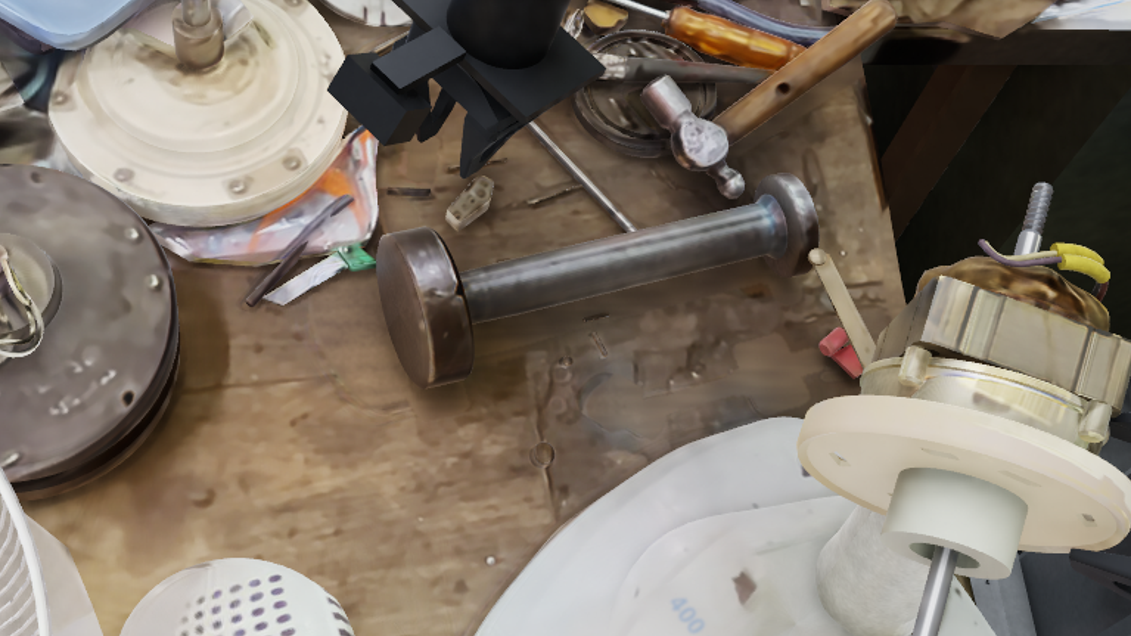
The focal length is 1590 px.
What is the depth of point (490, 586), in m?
0.856
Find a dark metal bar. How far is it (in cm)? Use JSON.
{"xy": [432, 357], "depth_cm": 83.8}
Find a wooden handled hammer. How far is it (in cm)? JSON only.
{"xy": [712, 143], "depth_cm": 94.9}
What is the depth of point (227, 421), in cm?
87.6
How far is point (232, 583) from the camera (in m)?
0.693
